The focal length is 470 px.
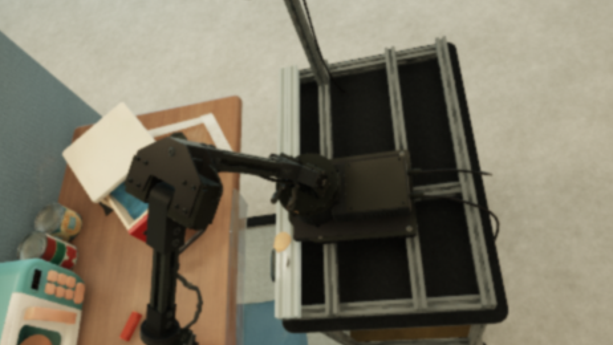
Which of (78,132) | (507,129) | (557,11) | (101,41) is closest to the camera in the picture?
(78,132)

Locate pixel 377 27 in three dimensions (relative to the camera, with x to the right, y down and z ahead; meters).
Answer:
(0.273, -0.560, 1.815)

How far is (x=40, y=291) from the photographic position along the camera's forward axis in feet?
2.45

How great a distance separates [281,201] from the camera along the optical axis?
2.357 feet

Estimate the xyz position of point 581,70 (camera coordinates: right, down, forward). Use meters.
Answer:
(0.878, -0.324, 1.513)

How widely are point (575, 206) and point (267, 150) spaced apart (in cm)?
98.9

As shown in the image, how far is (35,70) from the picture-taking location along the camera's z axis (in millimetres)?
967

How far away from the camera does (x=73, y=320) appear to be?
0.79 meters

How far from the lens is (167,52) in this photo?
2.07 meters

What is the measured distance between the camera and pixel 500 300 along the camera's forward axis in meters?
0.70

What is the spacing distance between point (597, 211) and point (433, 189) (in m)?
0.81

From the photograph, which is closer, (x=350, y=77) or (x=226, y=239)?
(x=226, y=239)

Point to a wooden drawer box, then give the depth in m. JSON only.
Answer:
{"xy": [109, 157], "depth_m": 0.843}

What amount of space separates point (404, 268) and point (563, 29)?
4.164ft

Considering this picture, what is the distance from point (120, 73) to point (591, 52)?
72.69 inches

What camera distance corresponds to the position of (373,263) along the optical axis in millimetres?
771

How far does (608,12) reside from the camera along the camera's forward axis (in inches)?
62.17

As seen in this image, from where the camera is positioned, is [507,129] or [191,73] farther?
[191,73]
